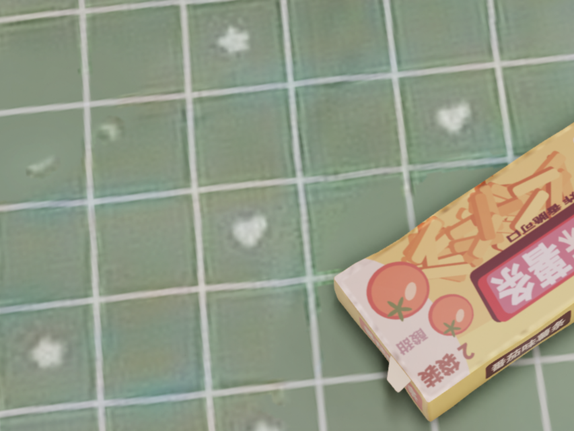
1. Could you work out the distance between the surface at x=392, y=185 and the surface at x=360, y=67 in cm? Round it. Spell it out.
six centimetres
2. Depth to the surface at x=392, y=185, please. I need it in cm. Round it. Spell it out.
one hundred one centimetres
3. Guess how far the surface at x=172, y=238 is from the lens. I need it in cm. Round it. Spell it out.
one hundred centimetres
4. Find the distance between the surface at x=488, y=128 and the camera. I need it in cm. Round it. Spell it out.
one hundred one centimetres
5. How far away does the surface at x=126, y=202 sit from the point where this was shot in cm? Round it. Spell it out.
one hundred one centimetres
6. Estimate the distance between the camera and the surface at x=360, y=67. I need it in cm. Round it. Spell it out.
one hundred three centimetres
